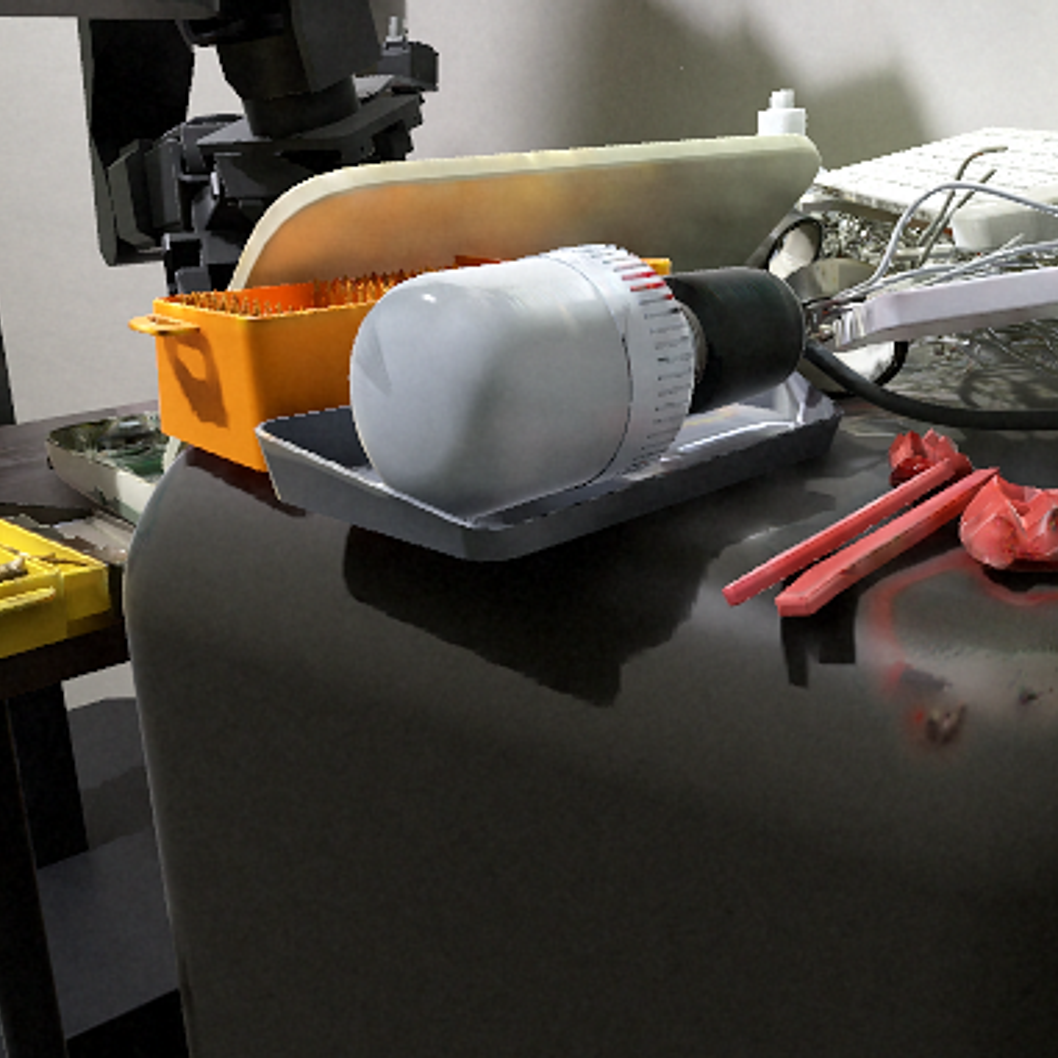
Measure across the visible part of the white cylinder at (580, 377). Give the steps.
Physical size ≈ 5.7 cm
Opposite edges: (557, 249), (600, 482)
Size in pixels = √((600 - 557)² + (482 - 249)²) = 237 px
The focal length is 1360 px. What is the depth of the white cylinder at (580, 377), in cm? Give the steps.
Depth = focal length · physical size / size in pixels = 1360 · 5.7 / 237 = 32.7 cm
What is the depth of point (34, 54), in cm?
155.9
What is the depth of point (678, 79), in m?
0.99
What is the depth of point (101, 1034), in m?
1.05
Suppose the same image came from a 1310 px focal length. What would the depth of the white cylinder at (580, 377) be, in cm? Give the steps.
Depth = focal length · physical size / size in pixels = 1310 · 5.7 / 237 = 31.5 cm
